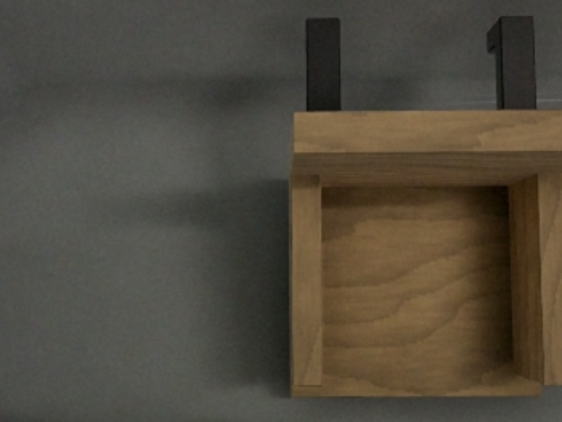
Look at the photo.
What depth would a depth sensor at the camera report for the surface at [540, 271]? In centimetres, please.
13.6 cm from the camera.

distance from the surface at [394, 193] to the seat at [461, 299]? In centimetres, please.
Best guess: 2.3 cm.

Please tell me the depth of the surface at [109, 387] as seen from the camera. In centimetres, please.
I'd say 15.8 cm.

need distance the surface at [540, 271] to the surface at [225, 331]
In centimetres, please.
6.2 cm

